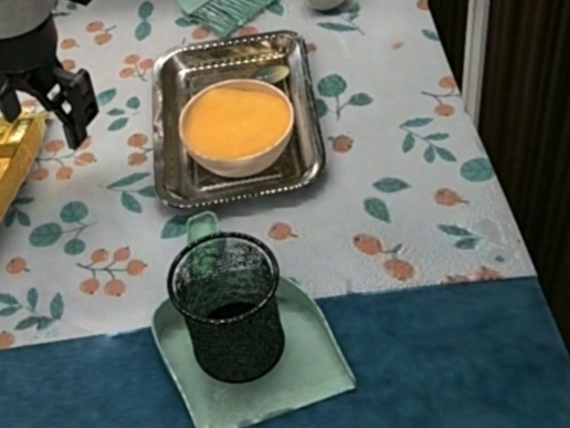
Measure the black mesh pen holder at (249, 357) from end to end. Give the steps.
True size ≈ 13.2 cm
Endpoints: (219, 232), (231, 383)
Size in the image = √((231 - 219)² + (383 - 232)²) = 151 px
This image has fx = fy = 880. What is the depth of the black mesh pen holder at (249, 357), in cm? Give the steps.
Distance from the camera = focal length · true size / size in the image = 880 · 13.2 / 151 = 76.9 cm
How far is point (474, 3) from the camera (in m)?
1.077
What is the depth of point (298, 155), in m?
0.926
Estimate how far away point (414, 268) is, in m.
0.811
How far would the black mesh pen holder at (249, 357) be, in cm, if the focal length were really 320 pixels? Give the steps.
Distance from the camera = focal length · true size / size in the image = 320 · 13.2 / 151 = 28.0 cm
